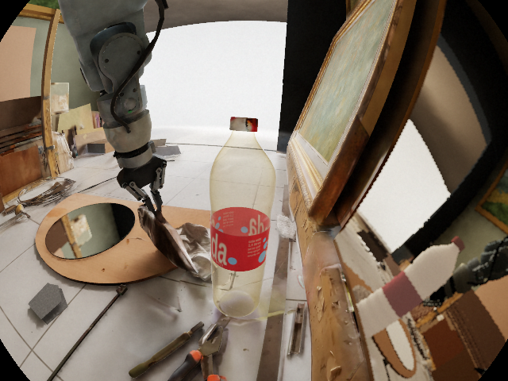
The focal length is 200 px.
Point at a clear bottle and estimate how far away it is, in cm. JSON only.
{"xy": [243, 217], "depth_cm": 22.8}
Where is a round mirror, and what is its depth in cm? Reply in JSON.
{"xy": [75, 228], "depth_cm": 43.8}
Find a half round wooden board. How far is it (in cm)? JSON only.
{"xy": [125, 255], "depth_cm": 39.7}
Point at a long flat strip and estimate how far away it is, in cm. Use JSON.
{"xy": [281, 269], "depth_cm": 43.2}
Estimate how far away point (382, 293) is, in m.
0.185
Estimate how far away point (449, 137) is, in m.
0.158
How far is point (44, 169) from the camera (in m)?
0.770
